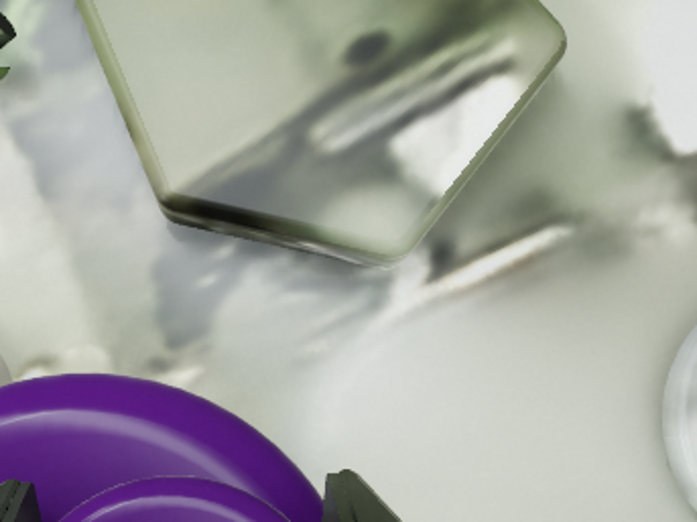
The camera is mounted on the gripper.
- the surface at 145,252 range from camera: 0.529 m
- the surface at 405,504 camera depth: 0.521 m
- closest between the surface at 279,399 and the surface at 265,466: the surface at 265,466
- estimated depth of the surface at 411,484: 0.522 m
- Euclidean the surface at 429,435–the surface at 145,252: 0.124 m
